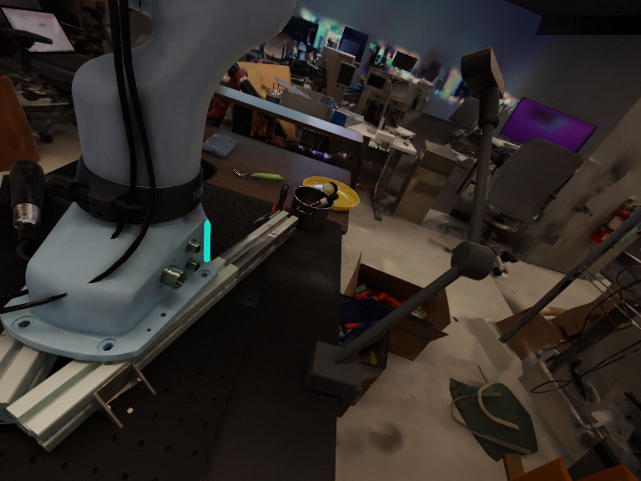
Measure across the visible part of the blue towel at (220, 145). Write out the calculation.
Physical size ≈ 8.5 cm
Edges: (205, 140), (231, 149)
Apparent size = √((231 − 205)² + (149 − 140)²) = 28 px
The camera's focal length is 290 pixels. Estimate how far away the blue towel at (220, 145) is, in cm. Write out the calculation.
Depth = focal length × physical size ÷ apparent size = 290 × 8.5 ÷ 28 = 88.0 cm
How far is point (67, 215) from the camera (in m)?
0.290
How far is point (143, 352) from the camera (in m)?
0.310
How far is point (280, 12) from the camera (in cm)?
25.1
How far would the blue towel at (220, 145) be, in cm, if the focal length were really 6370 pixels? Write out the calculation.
Depth = focal length × physical size ÷ apparent size = 6370 × 8.5 ÷ 28 = 1933.8 cm
